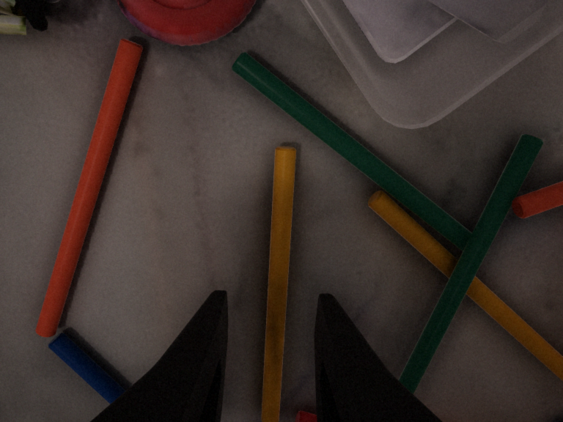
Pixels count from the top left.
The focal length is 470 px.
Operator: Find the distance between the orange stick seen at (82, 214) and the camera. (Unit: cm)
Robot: 10.9 cm.
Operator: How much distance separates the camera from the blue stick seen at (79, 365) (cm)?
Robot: 12.0 cm.
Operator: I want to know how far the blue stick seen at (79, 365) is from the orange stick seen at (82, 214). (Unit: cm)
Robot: 4.1 cm.
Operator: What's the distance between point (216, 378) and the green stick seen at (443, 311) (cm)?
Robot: 5.6 cm.
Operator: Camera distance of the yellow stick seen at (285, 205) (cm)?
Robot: 11.0 cm.
